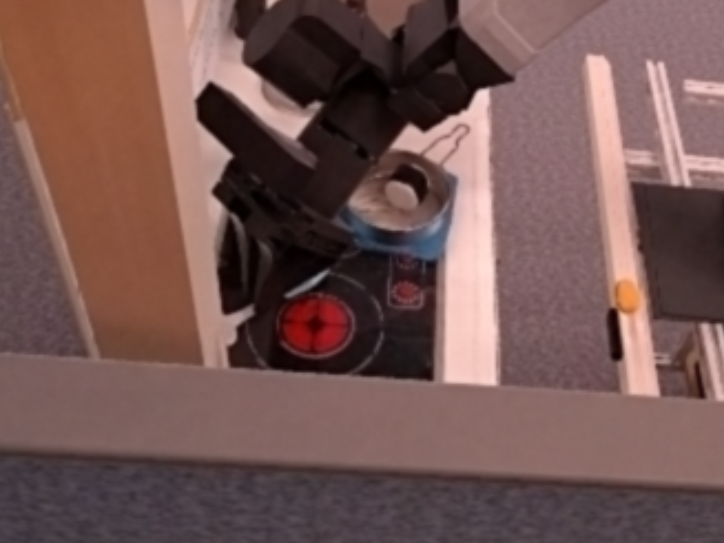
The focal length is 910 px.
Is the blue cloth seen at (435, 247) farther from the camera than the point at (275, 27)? yes
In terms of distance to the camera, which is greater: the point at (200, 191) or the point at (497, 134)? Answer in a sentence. Measured from the camera, the farther of the point at (200, 191) and the point at (497, 134) is the point at (497, 134).
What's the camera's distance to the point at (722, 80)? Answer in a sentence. By my estimate, the point at (722, 80) is 198.1 cm from the camera.
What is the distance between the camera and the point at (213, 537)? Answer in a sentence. Seen from the camera, the point at (213, 537) lies at a depth of 43.6 cm.
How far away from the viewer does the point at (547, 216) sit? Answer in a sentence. The estimated depth of the point at (547, 216) from the camera is 169.5 cm.
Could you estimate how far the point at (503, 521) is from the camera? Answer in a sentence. The estimated depth of the point at (503, 521) from the camera is 40.8 cm.
